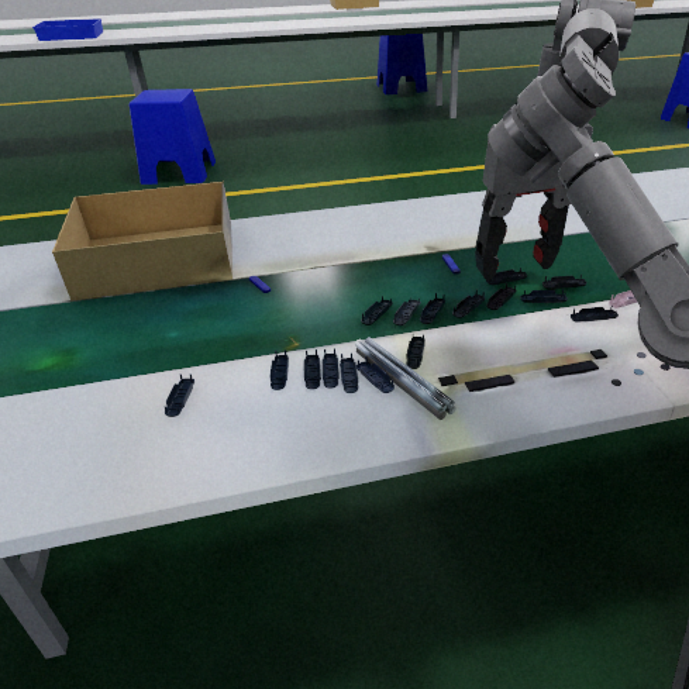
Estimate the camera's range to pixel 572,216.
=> 1.49 m.
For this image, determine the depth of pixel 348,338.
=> 1.13 m.
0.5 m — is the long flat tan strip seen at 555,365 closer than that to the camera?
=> No.
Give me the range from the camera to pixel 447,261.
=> 1.33 m.
